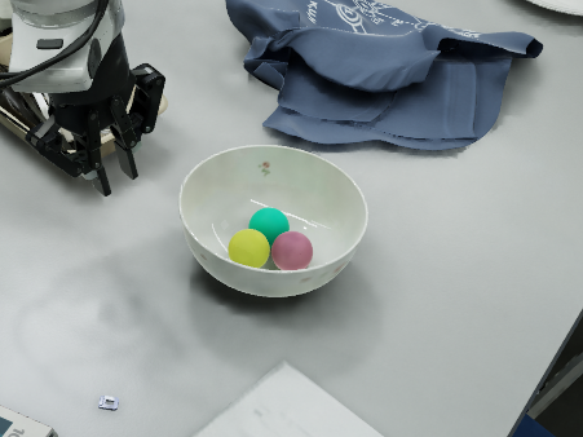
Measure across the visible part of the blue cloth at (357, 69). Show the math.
Actual span ≈ 30.1 cm
Opposite edges: (244, 37), (500, 111)
Apparent span = √((500 − 244)² + (111 − 37)²) = 266 px
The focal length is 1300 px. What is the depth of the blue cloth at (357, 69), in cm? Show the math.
Depth = focal length × actual span / apparent span = 1300 × 30.1 / 266 = 147.1 cm
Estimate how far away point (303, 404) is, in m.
1.121
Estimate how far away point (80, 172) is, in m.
1.149
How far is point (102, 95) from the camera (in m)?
1.085
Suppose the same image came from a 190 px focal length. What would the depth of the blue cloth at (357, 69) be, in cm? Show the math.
Depth = focal length × actual span / apparent span = 190 × 30.1 / 266 = 21.5 cm
